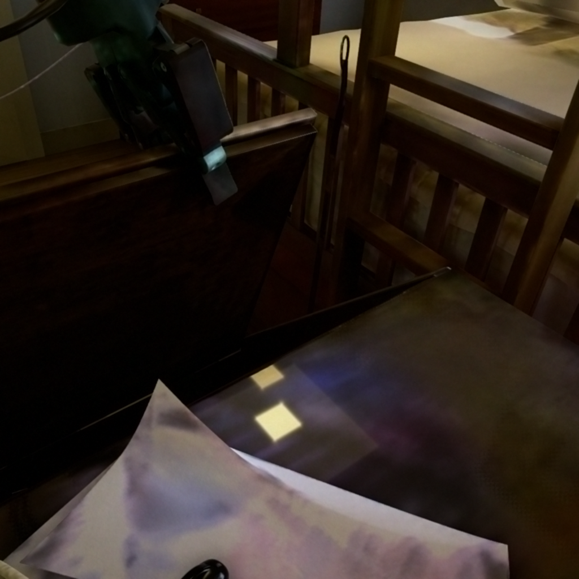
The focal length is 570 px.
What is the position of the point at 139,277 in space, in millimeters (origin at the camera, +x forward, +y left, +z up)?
(438, 115, 9)

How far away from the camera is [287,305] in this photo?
64.27 inches

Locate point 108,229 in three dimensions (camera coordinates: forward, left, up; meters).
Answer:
(0.373, 0.118, 0.039)

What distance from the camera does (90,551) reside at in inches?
8.86

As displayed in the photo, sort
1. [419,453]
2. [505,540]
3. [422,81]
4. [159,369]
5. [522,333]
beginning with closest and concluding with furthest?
[505,540], [419,453], [522,333], [159,369], [422,81]

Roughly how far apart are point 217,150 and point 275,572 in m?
0.247

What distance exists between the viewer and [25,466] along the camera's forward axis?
0.549 metres

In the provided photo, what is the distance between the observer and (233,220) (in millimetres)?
456

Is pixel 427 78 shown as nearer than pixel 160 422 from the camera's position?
No

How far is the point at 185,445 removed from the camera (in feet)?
0.851

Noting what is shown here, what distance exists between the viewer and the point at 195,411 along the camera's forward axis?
11.40 inches

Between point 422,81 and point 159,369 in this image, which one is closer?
point 159,369

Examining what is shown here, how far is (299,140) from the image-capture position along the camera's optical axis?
0.426 metres

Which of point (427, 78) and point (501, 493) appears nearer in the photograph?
point (501, 493)

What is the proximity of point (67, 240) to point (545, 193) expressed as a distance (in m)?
0.621

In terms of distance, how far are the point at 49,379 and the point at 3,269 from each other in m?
0.158

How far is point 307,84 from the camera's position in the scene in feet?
3.903

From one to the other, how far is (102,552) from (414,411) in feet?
0.527

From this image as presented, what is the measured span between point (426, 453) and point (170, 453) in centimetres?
12.1

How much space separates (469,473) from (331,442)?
0.217ft

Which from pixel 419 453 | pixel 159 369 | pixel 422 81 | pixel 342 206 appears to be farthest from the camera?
pixel 342 206

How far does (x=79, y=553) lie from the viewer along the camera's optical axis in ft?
0.735

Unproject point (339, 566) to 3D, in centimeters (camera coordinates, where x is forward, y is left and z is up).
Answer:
(22.5, -2.0, -10.9)
